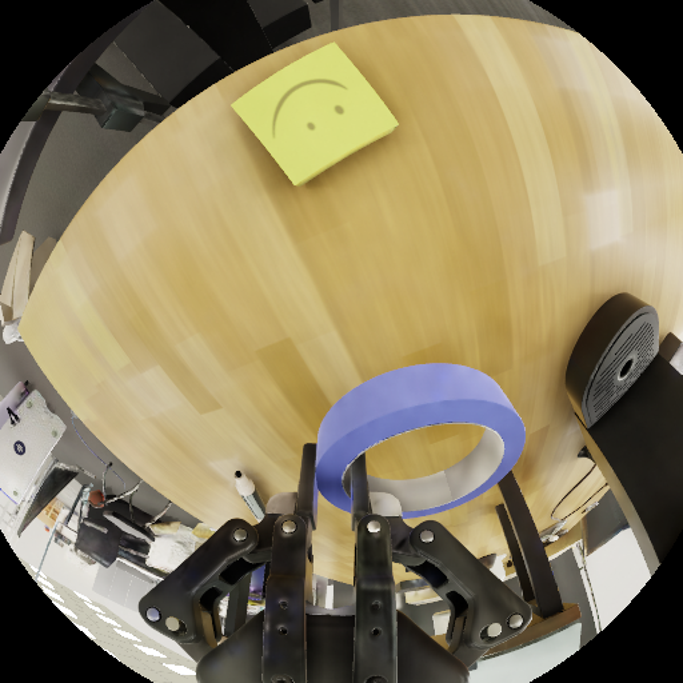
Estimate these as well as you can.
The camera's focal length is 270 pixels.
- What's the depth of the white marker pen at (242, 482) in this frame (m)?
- 0.216 m
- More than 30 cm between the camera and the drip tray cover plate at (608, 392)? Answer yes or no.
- No
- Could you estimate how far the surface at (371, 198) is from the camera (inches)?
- 4.6 in
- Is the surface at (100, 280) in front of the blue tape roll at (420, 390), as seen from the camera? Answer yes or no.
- No
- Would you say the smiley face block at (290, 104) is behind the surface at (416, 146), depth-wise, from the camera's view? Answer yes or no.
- No
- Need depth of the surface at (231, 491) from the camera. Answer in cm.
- 25.5 cm
